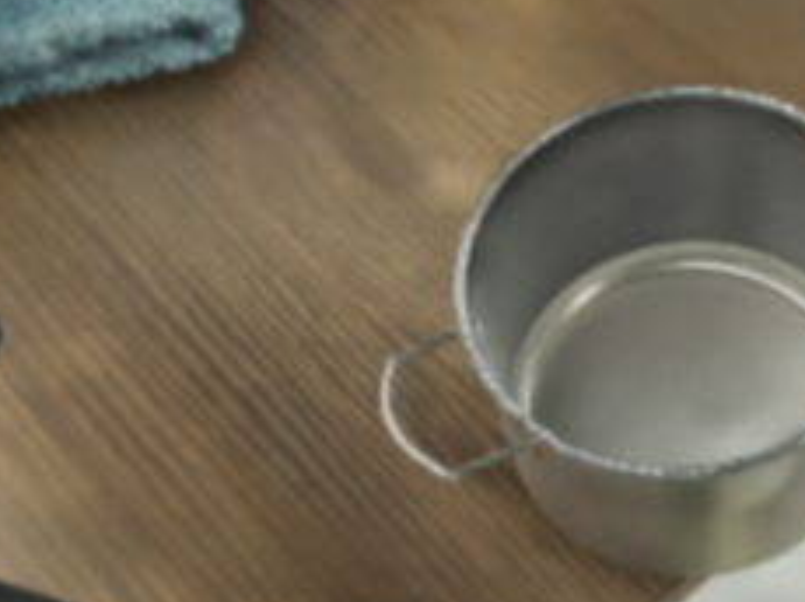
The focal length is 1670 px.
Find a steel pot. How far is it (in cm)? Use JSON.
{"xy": [589, 292], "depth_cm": 42.3}
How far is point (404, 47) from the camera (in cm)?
46.3
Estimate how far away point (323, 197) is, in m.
0.445
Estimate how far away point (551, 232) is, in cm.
39.4
